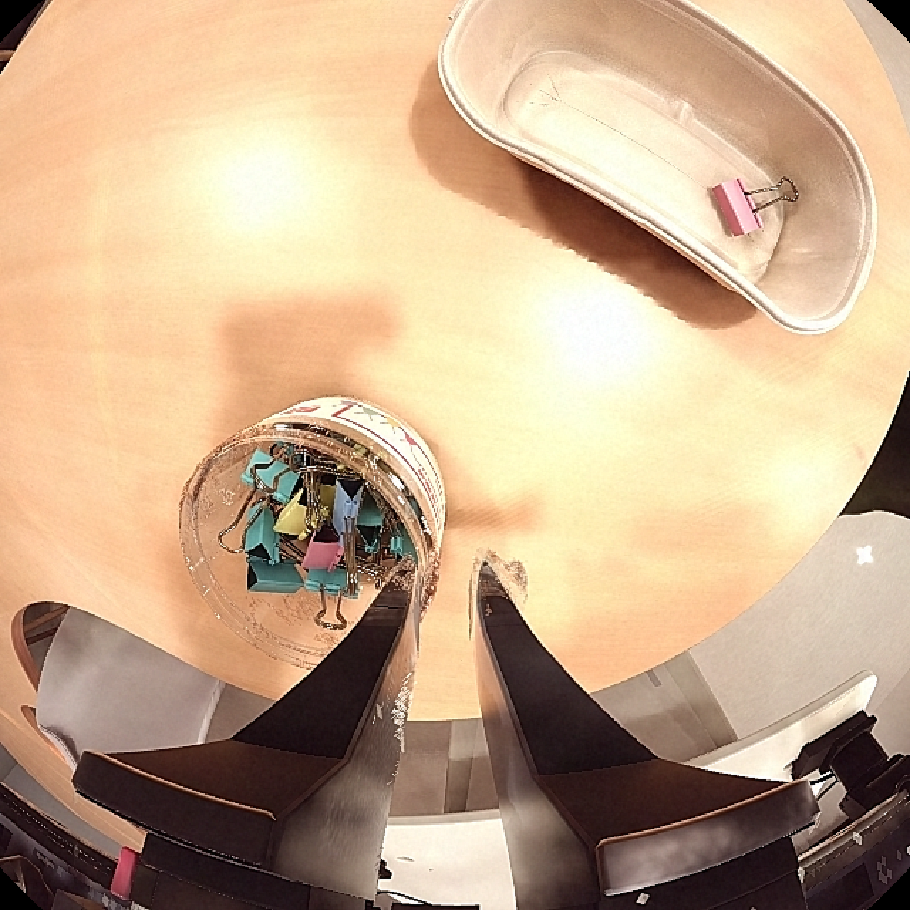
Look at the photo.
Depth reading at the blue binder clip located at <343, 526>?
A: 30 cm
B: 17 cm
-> B
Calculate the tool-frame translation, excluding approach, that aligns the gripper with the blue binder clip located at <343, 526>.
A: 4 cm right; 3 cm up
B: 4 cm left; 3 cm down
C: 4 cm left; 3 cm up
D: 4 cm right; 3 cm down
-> B
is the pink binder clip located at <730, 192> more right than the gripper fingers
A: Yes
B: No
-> A
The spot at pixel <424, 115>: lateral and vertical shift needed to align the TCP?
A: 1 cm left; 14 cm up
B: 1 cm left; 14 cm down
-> A
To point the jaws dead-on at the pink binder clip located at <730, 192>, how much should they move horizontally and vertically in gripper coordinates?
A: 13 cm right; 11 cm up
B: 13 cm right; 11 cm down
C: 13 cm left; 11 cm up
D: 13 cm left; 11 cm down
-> A
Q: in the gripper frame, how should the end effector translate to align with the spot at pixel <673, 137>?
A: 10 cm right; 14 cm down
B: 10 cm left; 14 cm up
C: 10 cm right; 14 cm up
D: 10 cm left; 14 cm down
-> C
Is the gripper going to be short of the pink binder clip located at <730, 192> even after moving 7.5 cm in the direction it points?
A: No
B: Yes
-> B
